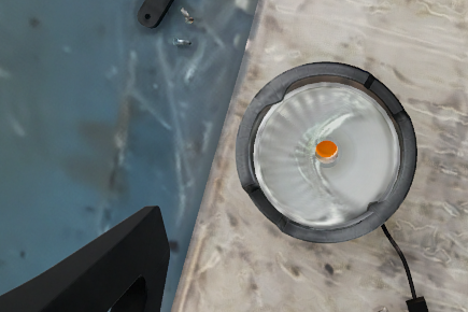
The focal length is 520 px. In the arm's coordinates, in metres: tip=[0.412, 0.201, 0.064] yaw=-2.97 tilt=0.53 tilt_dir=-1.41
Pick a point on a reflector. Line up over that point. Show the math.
Reflector: at (357, 178)
Where the gripper would land: (332, 176)
Offset right in the image ≈ 0.008 m
Offset up in the image ≈ 0.001 m
Image right, in the arm's axes = (cos(yaw), sin(yaw)) = (cos(-2.97), sin(-2.97)) = (-0.985, -0.171)
Image up, in the arm's axes = (-sin(yaw), cos(yaw)) = (0.171, -0.985)
Move = offset right × image right + offset up × image up = 0.008 × (-0.985, -0.171) + 0.001 × (0.171, -0.985) = (-0.008, -0.002) m
New position = tip + move = (0.412, 0.201) + (-0.008, -0.002) = (0.404, 0.199) m
Length of the move = √((-0.008)² + (-0.002)²) = 0.008 m
Lined up before moving (within 0.02 m)? 0.008 < 0.02, so yes
